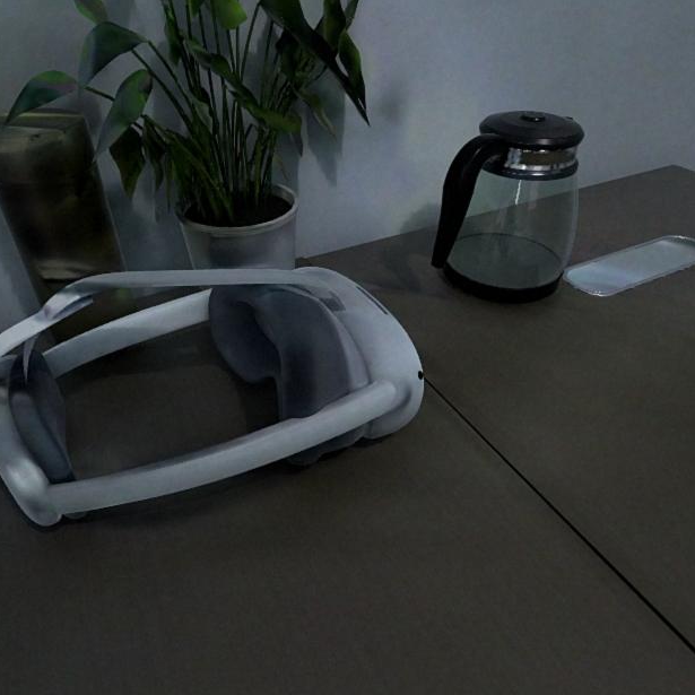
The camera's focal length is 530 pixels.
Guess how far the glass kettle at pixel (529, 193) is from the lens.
~503 millimetres.
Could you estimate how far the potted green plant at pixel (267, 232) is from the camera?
~465 millimetres.
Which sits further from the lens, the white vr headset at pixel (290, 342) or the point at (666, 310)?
The point at (666, 310).
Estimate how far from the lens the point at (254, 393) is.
~457 millimetres.
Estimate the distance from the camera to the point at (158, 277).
~354 millimetres.
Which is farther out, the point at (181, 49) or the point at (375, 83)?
The point at (375, 83).
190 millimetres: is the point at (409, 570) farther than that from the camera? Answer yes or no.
Yes.
